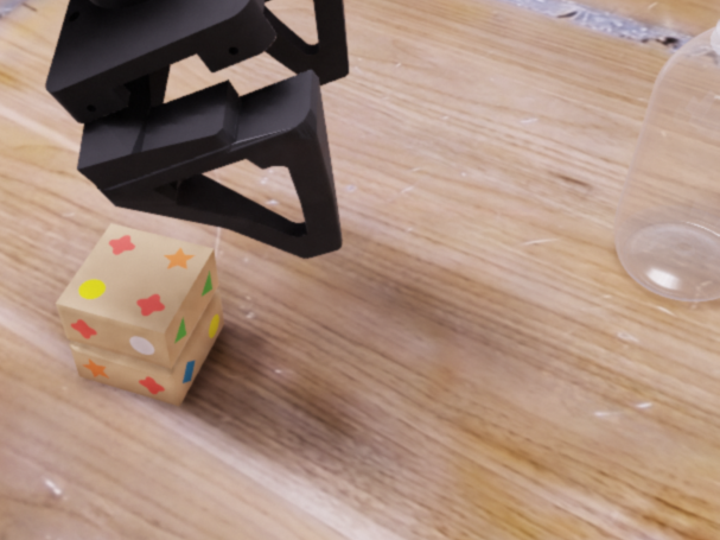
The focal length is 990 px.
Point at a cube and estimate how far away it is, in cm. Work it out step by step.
Position in the image: (120, 331)
Opposite edges: (117, 388), (163, 236)
Size in pixels = √((163 - 117)² + (388 - 236)²) = 159 px
Physical size ≈ 6.6 cm
Depth = focal length · physical size / size in pixels = 990 · 6.6 / 159 = 41.1 cm
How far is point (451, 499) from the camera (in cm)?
37.4
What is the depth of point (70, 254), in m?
0.473
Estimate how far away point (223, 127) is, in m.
0.256
